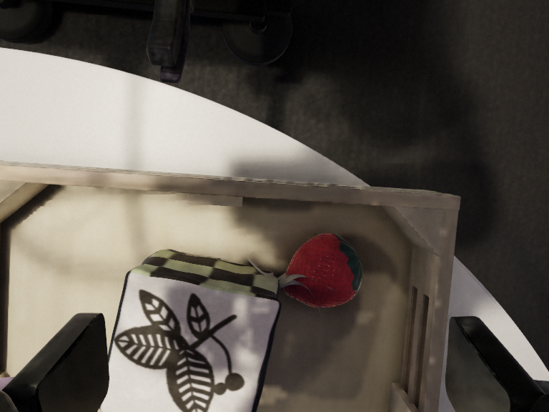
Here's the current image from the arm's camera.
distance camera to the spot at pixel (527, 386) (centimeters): 9.6
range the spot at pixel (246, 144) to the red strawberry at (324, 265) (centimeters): 9.5
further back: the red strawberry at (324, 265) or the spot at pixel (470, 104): spot at pixel (470, 104)
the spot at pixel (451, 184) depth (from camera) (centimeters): 111.8
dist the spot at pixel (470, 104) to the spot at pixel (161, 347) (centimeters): 100.0
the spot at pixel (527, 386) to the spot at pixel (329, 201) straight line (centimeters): 20.3
